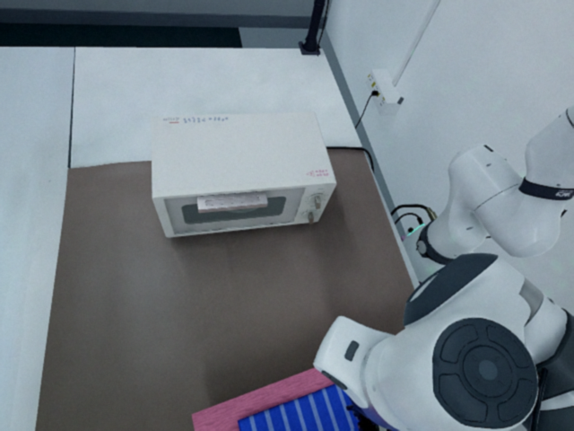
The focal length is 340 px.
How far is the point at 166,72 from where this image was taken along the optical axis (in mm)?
1065

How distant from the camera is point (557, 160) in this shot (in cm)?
56.2

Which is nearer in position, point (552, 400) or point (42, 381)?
point (552, 400)

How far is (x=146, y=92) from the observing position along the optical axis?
3.322 feet

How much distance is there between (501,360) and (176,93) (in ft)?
3.397

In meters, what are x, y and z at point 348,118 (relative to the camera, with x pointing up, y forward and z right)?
(0.304, 1.086, 0.194)

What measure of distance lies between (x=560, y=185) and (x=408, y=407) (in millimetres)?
526

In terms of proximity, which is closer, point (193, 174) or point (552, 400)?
point (552, 400)

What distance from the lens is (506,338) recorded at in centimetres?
23.8

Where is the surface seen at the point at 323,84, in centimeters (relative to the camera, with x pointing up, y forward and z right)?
(43.4, 114.6, 12.1)

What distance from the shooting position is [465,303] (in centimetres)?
27.5

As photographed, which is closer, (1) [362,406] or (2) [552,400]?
(2) [552,400]

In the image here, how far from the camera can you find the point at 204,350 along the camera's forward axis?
2.300 feet

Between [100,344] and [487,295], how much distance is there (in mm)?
690

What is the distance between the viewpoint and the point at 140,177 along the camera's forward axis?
872 mm

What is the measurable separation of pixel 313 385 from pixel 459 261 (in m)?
0.394

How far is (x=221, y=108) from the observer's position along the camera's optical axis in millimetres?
1028
